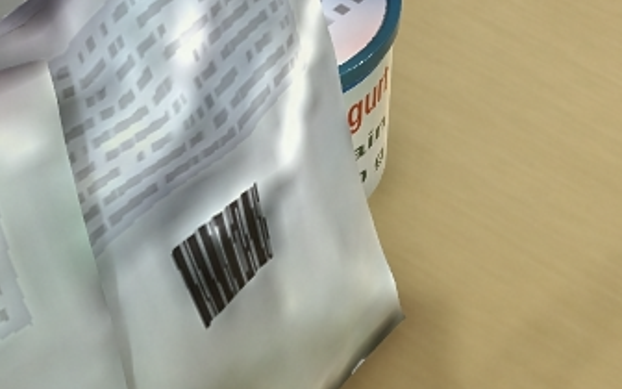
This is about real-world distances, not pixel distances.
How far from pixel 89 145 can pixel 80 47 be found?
2.7cm

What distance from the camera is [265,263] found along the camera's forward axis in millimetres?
437

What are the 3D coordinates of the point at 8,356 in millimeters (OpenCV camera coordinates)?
(-68, 37, 349)

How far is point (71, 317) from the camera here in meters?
0.36

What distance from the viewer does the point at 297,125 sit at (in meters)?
0.43

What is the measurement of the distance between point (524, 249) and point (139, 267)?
171 millimetres

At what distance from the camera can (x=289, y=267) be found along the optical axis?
44.5 centimetres

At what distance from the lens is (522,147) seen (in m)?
0.56

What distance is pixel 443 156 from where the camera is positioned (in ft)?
1.82

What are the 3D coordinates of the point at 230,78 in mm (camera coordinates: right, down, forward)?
(-21, -31, 407)

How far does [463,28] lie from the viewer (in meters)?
0.60

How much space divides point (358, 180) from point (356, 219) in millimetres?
12

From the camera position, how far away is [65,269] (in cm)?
34.9

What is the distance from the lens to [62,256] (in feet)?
1.14

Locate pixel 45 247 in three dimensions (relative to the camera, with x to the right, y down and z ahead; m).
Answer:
(-0.059, 0.012, 0.343)
